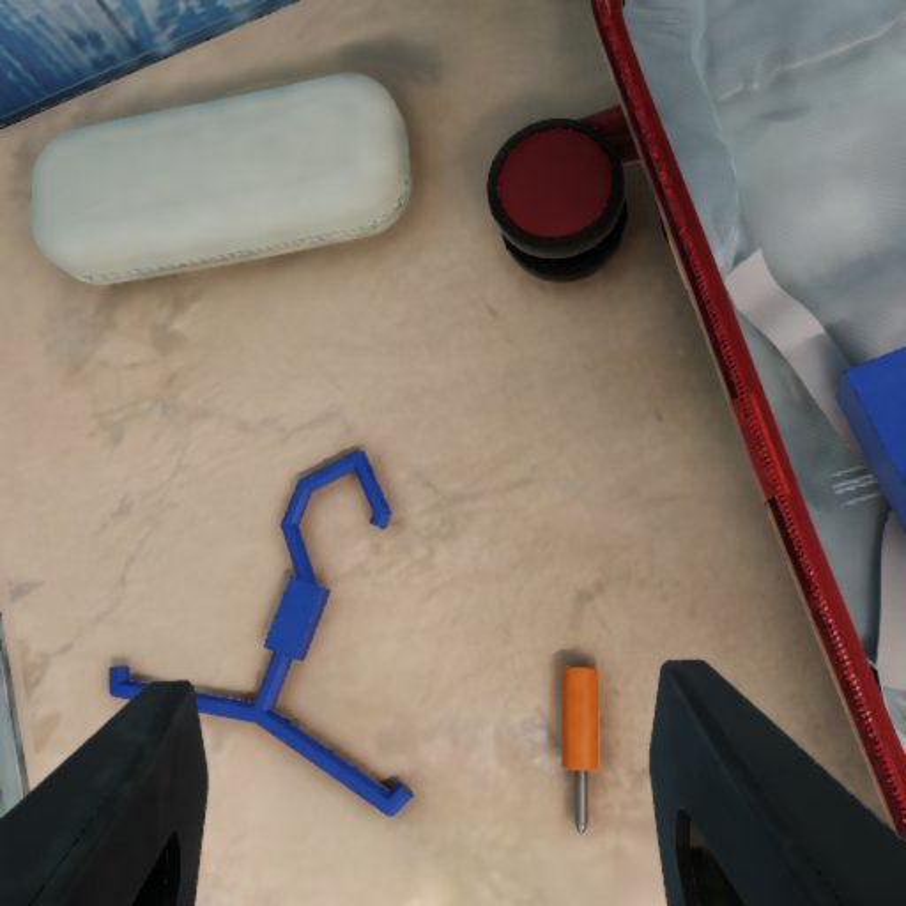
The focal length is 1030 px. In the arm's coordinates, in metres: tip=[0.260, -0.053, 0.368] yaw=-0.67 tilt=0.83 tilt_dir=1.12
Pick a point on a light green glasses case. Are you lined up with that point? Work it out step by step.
Light green glasses case: at (305, 186)
Going straight down, the gripper lands at: (628, 719)
Gap right in the picture ≈ -0.119 m
Gap up in the picture ≈ 0.225 m
Picture right, in the arm's axes = (cos(yaw), sin(yaw)) = (cos(-0.67), sin(-0.67)) = (0.784, -0.621)
Picture up, in the arm's axes = (-sin(yaw), cos(yaw)) = (0.621, 0.784)
Move = gap right · picture right + gap up · picture up = -0.119 · (0.784, -0.621) + 0.225 · (0.621, 0.784) = (0.046, 0.250) m
Target = tip + move = (0.260, -0.053) + (0.046, 0.250) = (0.306, 0.197) m
Distance to move = √(0.046² + 0.250²) = 0.254 m
Lined up (within 0.02 m)? 0.254 ≥ 0.02, so no
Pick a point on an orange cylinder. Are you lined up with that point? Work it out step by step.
Orange cylinder: at (583, 714)
Going straight down, the gripper lands at: (628, 719)
Gap right in the picture ≈ -0.017 m
Gap up in the picture ≈ 0.002 m
Picture right, in the arm's axes = (cos(yaw), sin(yaw)) = (cos(-0.67), sin(-0.67)) = (0.784, -0.621)
Picture up, in the arm's axes = (-sin(yaw), cos(yaw)) = (0.621, 0.784)
Move = gap right · picture right + gap up · picture up = -0.017 · (0.784, -0.621) + 0.002 · (0.621, 0.784) = (-0.012, 0.012) m
Target = tip + move = (0.260, -0.053) + (-0.012, 0.012) = (0.248, -0.041) m
Distance to move = √((-0.012)² + 0.012²) = 0.017 m
Lined up (within 0.02 m)? 0.017 < 0.02, so yes
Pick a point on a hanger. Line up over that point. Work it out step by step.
Hanger: at (289, 630)
Going straight down, the gripper lands at: (628, 719)
Gap right in the picture ≈ -0.138 m
Gap up in the picture ≈ 0.040 m
Picture right, in the arm's axes = (cos(yaw), sin(yaw)) = (cos(-0.67), sin(-0.67)) = (0.784, -0.621)
Picture up, in the arm's axes = (-sin(yaw), cos(yaw)) = (0.621, 0.784)
Move = gap right · picture right + gap up · picture up = -0.138 · (0.784, -0.621) + 0.040 · (0.621, 0.784) = (-0.083, 0.117) m
Target = tip + move = (0.260, -0.053) + (-0.083, 0.117) = (0.177, 0.064) m
Distance to move = √((-0.083)² + 0.117²) = 0.143 m
Lined up before moving (within 0.02 m)? 0.143 ≥ 0.02, so no
